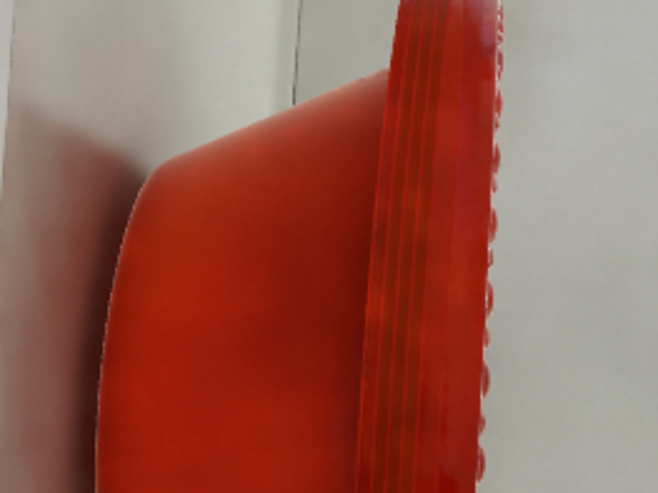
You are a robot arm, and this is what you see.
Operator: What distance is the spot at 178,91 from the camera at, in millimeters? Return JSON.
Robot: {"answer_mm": 283}
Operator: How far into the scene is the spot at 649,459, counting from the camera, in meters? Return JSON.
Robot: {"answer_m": 0.457}
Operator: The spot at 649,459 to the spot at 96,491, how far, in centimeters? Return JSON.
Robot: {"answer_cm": 26.9}
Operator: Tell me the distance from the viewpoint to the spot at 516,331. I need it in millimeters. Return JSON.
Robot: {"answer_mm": 462}
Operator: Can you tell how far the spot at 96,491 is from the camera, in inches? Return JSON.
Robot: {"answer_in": 8.8}
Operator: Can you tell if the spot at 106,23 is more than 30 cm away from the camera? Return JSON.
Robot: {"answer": false}
